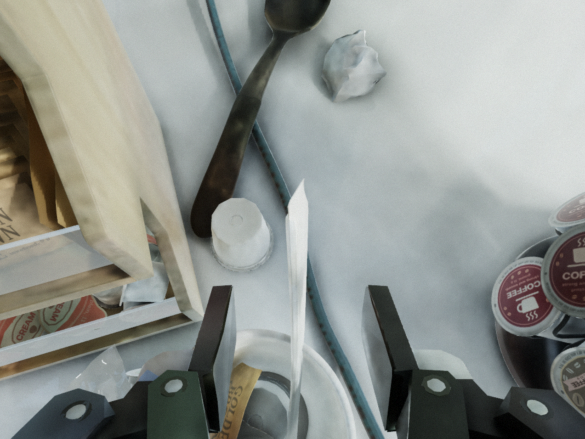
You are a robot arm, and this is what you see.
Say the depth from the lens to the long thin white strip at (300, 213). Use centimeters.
13 cm

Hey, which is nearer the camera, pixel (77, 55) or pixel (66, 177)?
pixel (66, 177)

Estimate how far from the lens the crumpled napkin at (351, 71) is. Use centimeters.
37 cm

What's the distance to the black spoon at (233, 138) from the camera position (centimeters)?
34 cm

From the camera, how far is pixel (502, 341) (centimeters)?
30 cm

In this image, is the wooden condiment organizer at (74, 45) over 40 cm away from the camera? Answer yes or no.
no

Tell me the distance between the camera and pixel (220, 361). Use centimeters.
11 cm

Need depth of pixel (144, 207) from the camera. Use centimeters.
22 cm

